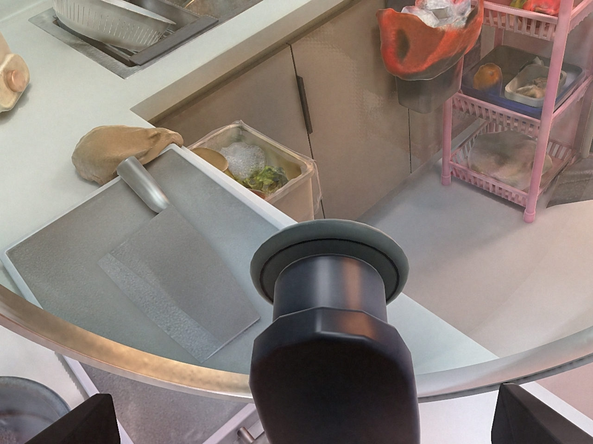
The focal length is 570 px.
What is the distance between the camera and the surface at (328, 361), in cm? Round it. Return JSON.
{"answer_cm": 13}
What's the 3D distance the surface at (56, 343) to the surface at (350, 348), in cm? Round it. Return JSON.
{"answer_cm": 17}
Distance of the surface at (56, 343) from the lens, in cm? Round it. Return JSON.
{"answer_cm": 25}
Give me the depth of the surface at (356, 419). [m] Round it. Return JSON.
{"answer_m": 0.14}
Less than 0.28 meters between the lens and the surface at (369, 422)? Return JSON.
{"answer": true}
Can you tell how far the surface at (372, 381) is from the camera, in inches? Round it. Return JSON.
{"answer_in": 5}
